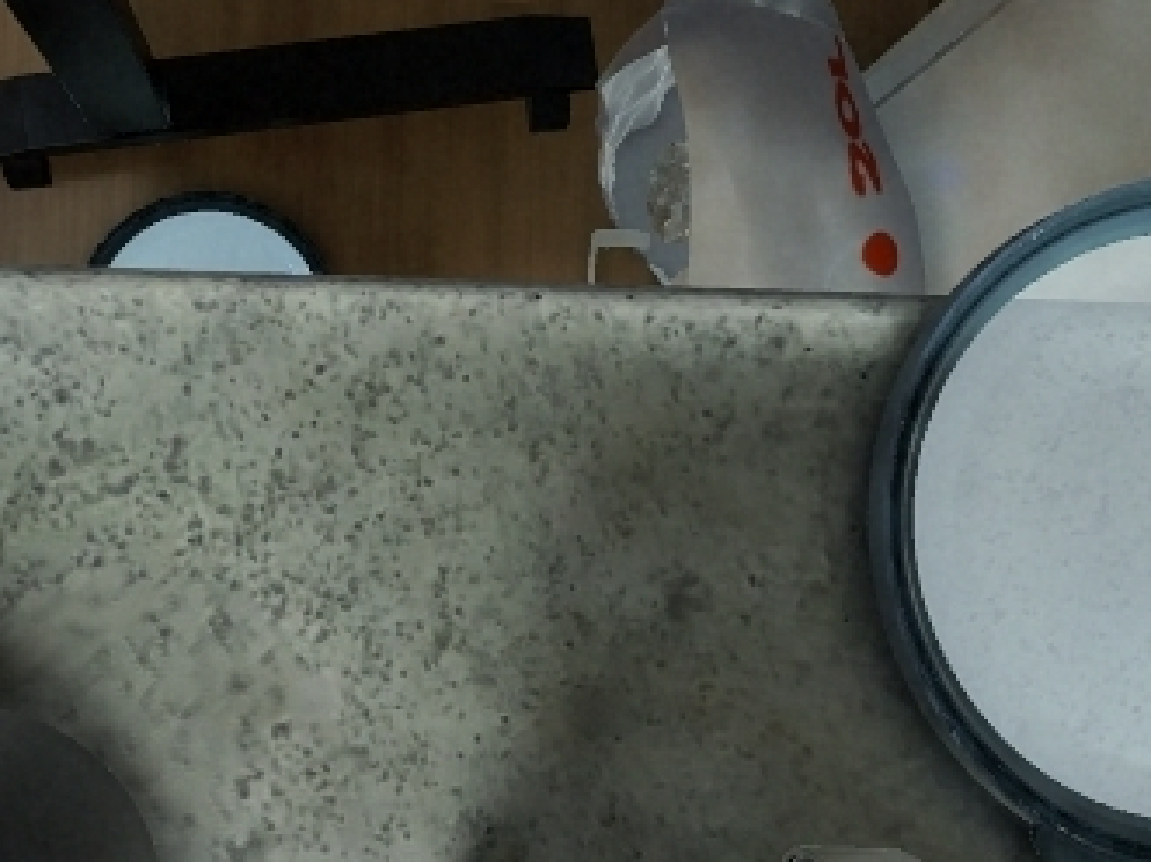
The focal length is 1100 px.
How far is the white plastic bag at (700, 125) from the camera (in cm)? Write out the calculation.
Real size ≈ 27.0 cm
Opposite edges: (594, 122), (882, 132)
Apparent size = √((882 − 594)² + (132 − 122)²) = 288 px
Depth = focal length × real size ÷ apparent size = 1100 × 27.0 ÷ 288 = 103.1 cm
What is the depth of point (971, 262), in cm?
97.7
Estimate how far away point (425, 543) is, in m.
0.397
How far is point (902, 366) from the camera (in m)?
0.402
